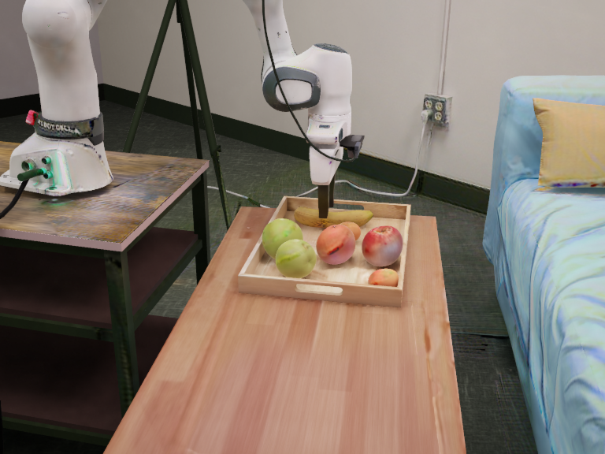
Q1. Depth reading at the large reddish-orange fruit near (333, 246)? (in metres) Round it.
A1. 1.4 m

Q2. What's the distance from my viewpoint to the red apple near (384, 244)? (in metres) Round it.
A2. 1.3 m

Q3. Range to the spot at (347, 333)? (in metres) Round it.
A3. 1.2 m

